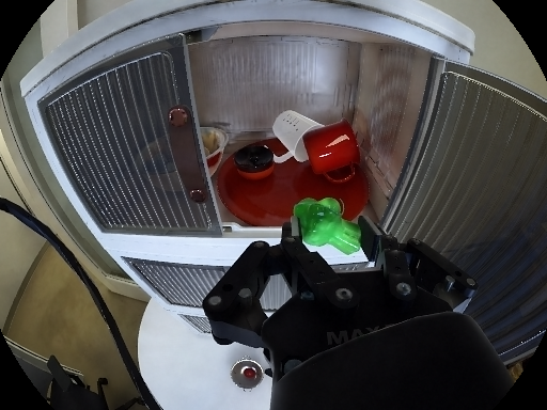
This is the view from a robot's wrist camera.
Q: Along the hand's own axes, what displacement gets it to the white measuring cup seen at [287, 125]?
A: 3.0 cm left, 9.0 cm up, 22.7 cm forward.
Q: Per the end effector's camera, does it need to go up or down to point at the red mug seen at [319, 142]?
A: Up.
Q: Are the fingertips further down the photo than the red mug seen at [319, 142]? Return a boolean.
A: True.
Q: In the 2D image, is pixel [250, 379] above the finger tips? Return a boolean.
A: False.
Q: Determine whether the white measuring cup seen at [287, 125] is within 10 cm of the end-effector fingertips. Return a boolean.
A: False
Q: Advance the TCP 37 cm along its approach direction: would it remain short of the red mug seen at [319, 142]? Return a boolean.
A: False
